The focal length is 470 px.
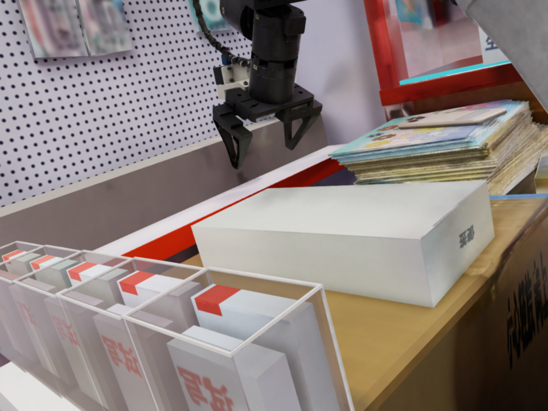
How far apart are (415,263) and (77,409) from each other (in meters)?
0.311

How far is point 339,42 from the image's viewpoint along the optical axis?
1021mm

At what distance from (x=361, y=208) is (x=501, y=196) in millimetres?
230

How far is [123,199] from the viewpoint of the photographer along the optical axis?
2.506 feet

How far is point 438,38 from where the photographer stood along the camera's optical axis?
3.723 feet

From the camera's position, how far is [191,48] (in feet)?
3.354

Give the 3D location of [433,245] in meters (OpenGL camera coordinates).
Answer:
(0.134, -0.033, -0.392)

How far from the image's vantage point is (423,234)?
38.4cm

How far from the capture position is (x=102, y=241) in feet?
2.424

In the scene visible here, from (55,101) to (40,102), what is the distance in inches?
0.94

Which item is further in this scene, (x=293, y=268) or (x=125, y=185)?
(x=125, y=185)

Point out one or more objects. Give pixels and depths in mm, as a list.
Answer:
- white box [421, 218]: 420 mm
- beige phone [482, 115]: 676 mm
- picture book [391, 132]: 790 mm

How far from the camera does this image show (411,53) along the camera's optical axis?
1043 millimetres

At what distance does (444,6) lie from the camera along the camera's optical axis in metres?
1.104

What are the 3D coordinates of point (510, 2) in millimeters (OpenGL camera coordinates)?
(132, 113, -259)

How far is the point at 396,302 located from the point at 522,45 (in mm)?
235

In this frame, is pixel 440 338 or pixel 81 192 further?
pixel 81 192

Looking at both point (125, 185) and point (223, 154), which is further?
point (223, 154)
